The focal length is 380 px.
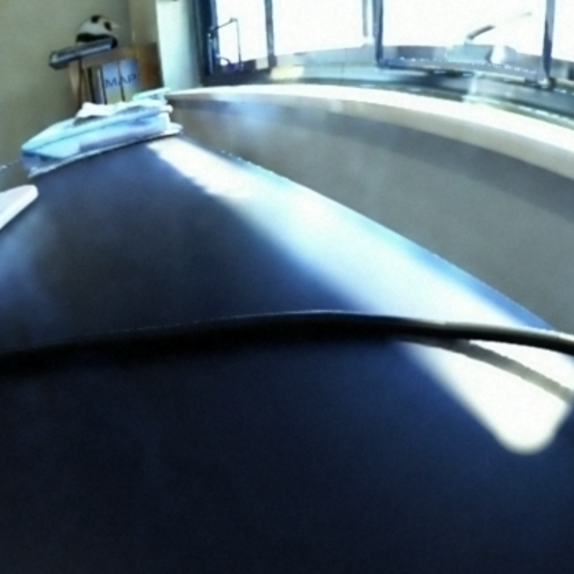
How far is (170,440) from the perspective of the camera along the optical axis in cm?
8.7

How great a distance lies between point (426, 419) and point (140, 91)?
1.361 m

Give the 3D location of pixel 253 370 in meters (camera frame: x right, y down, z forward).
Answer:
(-0.010, 0.024, 0.108)

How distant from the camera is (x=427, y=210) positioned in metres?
0.300

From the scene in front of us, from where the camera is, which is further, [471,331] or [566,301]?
[566,301]

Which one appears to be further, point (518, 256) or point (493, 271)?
point (493, 271)

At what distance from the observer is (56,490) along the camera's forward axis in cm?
7.2

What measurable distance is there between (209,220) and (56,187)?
23.6 centimetres

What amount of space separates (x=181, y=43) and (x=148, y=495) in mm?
1289

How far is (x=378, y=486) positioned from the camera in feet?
0.242

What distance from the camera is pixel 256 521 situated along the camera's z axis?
69 millimetres

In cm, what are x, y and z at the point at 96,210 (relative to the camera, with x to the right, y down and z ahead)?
(-13.6, -5.6, 24.2)

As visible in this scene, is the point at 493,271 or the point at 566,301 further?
the point at 493,271

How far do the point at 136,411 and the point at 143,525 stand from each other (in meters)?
0.035

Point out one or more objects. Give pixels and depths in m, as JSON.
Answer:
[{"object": "black cable", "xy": [423, 323], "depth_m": 0.112}]

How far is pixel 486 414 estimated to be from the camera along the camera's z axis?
0.087m

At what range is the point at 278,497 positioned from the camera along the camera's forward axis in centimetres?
7.3

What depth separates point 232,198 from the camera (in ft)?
0.765
